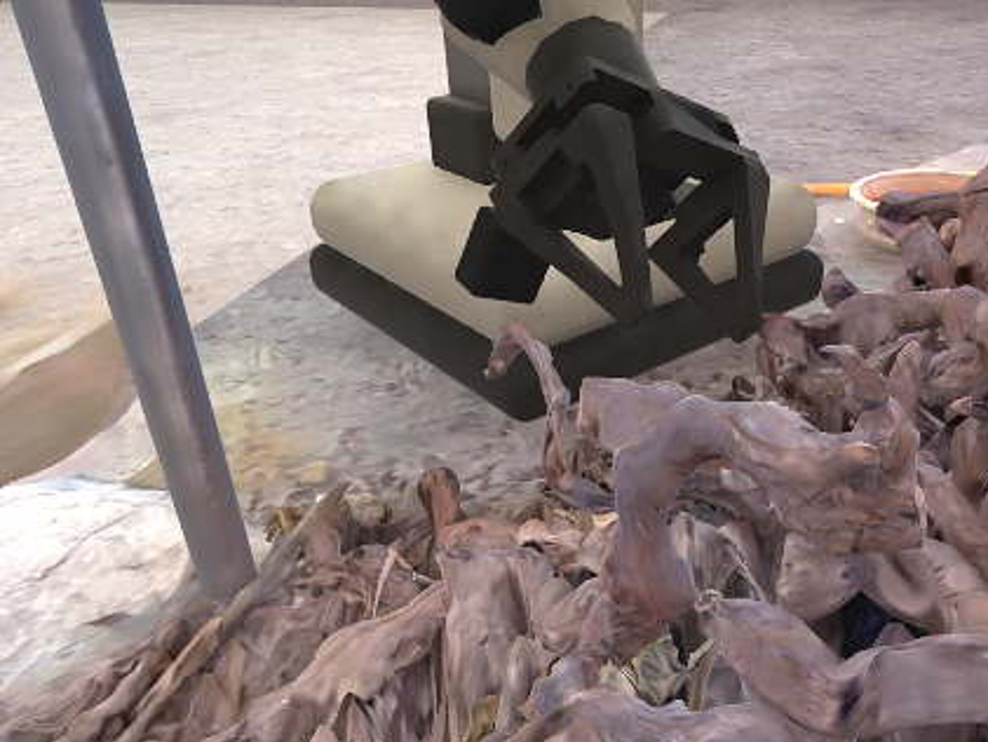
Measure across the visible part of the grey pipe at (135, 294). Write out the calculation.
Physical size ≈ 4.4 cm
Edges: (108, 303), (177, 281)
Apparent size = √((177 − 108)² + (303 − 281)²) = 72 px
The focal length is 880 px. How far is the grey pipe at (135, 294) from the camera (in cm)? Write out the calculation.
Distance from the camera = focal length × physical size ÷ apparent size = 880 × 4.4 ÷ 72 = 53.8 cm
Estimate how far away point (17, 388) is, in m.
1.214
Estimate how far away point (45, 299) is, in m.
1.473
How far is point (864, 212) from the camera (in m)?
1.407
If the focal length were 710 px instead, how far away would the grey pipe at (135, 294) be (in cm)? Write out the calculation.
Distance from the camera = focal length × physical size ÷ apparent size = 710 × 4.4 ÷ 72 = 43.4 cm
